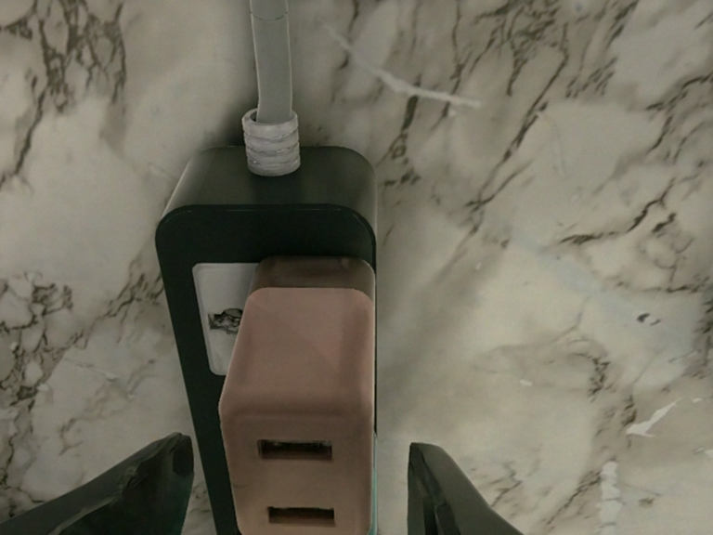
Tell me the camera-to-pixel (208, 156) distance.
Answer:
17.0 centimeters.
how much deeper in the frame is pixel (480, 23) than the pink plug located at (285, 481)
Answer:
3.0 centimeters.
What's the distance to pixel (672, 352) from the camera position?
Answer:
21.0 centimeters.
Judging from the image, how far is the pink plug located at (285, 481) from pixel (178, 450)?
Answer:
2.5 centimeters.
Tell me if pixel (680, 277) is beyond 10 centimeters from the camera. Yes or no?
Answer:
Yes.
